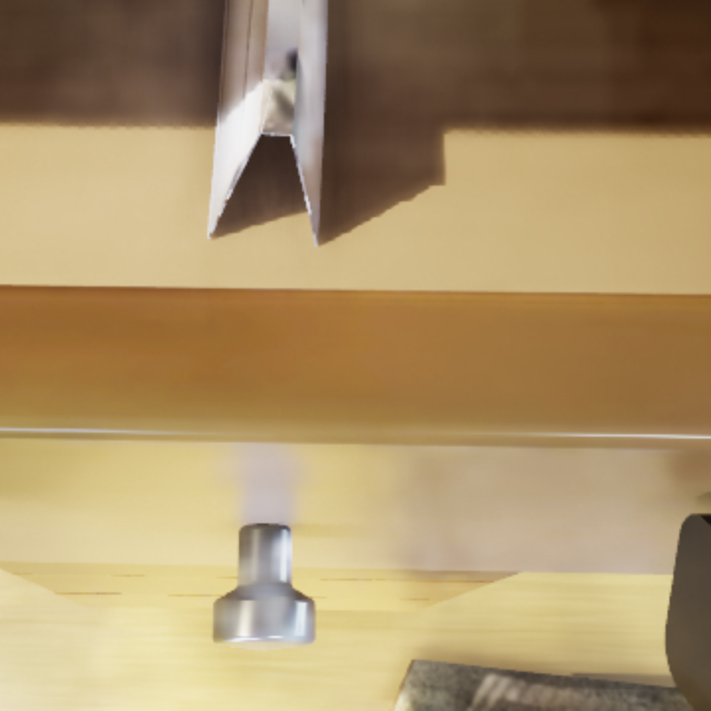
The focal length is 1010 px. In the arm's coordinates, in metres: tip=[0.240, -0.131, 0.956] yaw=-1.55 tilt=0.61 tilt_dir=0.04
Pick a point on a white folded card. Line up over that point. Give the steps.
White folded card: pixel (269, 34)
Where the gripper would land: (252, 661)
Offset right in the picture ≈ -0.004 m
Offset up in the picture ≈ 0.100 m
Picture right, in the arm's axes = (cos(yaw), sin(yaw)) = (cos(-1.55), sin(-1.55)) = (0.021, -1.000)
Picture up, in the arm's axes = (-sin(yaw), cos(yaw)) = (1.000, 0.021)
Move = offset right × picture right + offset up × picture up = -0.004 × (0.021, -1.000) + 0.100 × (1.000, 0.021) = (0.100, 0.006) m
New position = tip + move = (0.240, -0.131) + (0.100, 0.006) = (0.340, -0.125) m
Distance to move = √(0.100² + 0.006²) = 0.100 m
Already lined up (within 0.02 m)? 0.100 ≥ 0.02, so no
